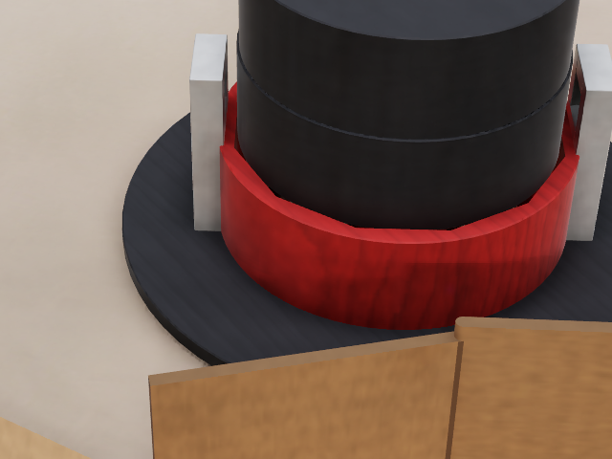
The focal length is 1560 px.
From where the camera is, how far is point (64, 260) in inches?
13.75

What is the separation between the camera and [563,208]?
33.3 centimetres

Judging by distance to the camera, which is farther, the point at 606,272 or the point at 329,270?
the point at 606,272

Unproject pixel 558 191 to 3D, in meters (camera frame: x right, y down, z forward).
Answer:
(0.053, -0.008, 0.326)

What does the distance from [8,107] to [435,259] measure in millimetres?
134

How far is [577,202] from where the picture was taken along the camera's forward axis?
1.129ft

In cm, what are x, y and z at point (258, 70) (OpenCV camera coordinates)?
(-1.0, -3.2, 31.3)

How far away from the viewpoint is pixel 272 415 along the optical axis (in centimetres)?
25.7

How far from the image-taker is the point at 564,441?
270mm

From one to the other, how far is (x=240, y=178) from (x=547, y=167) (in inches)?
2.54

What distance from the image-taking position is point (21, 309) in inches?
13.25

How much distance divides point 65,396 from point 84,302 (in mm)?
28

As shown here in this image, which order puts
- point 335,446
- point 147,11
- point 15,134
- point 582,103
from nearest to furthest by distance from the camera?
point 335,446, point 582,103, point 15,134, point 147,11

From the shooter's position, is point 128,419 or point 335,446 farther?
point 128,419

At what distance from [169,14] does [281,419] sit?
197mm

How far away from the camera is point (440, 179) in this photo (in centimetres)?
30.8

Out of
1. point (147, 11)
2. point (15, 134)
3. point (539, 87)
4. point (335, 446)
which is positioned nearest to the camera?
point (335, 446)

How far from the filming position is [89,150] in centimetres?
38.1

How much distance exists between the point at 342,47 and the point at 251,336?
0.223ft

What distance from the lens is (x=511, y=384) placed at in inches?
10.32

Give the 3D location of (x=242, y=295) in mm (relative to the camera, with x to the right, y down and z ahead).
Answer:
(-14, 14, 335)

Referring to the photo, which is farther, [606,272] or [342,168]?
[606,272]
